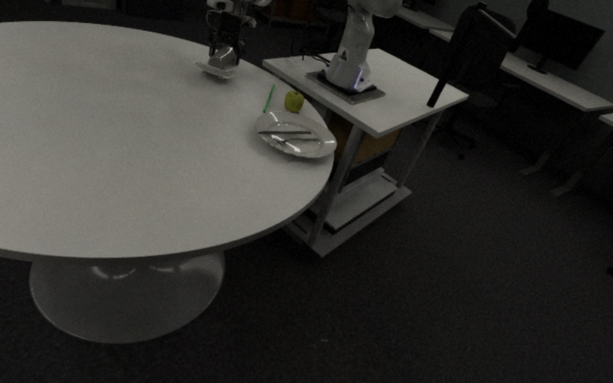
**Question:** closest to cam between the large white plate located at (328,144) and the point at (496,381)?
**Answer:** the large white plate located at (328,144)

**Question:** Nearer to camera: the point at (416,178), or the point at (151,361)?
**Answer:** the point at (151,361)

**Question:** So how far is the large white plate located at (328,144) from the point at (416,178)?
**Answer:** 1.74m

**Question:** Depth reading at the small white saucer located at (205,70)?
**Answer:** 1.25m

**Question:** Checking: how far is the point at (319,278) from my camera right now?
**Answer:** 1.70m

